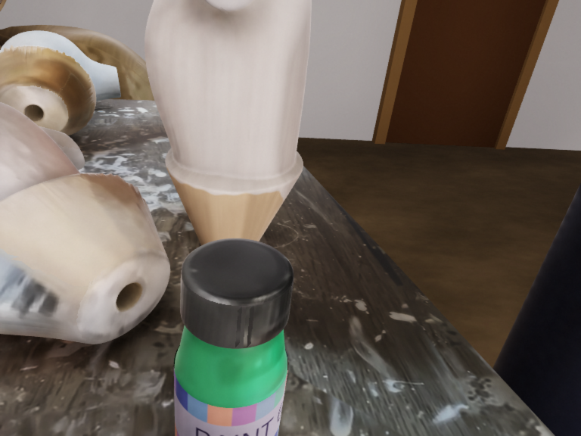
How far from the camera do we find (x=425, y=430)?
0.630 ft

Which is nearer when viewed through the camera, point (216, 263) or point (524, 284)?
point (216, 263)

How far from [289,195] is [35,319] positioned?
0.23m

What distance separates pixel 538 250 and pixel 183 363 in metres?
2.02

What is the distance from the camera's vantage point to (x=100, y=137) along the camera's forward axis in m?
0.44

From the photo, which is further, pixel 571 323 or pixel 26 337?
pixel 571 323

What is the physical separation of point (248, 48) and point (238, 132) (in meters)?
0.04

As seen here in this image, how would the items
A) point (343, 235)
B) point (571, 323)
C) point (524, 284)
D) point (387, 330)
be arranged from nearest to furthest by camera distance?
1. point (387, 330)
2. point (343, 235)
3. point (571, 323)
4. point (524, 284)

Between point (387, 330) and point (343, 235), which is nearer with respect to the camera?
point (387, 330)

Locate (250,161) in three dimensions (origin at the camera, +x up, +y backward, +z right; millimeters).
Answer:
(29, -234, -21)

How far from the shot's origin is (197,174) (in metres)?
0.24

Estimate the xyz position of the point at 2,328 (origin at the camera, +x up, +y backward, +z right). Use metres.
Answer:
(-0.046, -0.187, -0.120)

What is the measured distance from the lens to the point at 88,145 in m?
0.42

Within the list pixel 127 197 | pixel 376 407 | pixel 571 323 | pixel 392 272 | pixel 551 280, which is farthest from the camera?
pixel 551 280

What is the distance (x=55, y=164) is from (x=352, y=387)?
185mm

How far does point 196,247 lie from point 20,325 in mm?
122

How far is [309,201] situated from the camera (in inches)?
14.53

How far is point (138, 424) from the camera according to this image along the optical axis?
0.18 metres

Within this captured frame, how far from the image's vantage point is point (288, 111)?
0.23 metres

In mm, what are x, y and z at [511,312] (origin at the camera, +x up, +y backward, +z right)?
(-313, -1479, 727)

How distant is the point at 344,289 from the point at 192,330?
15.0 centimetres

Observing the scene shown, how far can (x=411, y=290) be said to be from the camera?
0.28 m

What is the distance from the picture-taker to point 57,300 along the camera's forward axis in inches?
7.08
